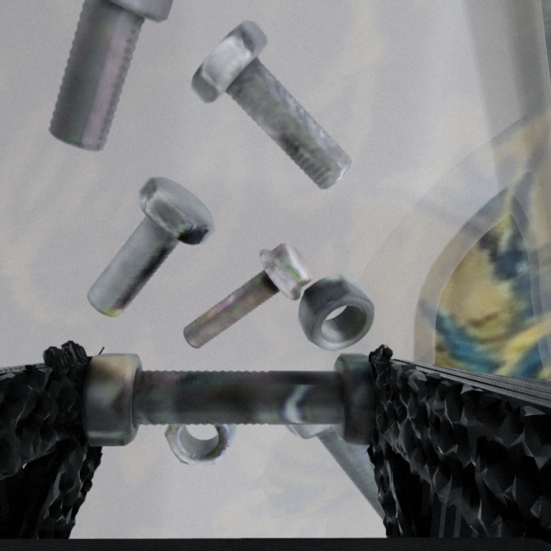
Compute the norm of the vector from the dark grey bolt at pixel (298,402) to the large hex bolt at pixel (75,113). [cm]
8 centimeters

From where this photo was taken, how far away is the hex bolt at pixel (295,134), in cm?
12 centimeters

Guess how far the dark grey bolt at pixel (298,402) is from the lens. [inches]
4 inches

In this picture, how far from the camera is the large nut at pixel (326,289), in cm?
12 centimeters

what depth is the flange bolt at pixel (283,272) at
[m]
0.12 meters

